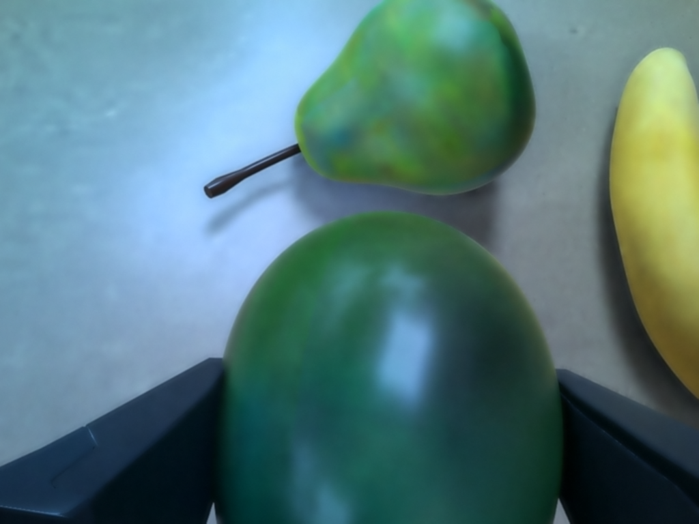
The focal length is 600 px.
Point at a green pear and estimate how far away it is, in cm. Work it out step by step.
Pixel: (381, 125)
Endpoints: (367, 13), (370, 183)
Apparent size = sqrt((370 - 367)^2 + (183 - 13)^2) = 170 px
Real size: about 5.4 cm
Depth = focal length * real size / apparent size = 600 * 5.4 / 170 = 19.1 cm
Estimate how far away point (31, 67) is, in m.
0.223
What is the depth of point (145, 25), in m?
0.237
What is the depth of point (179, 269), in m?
0.203
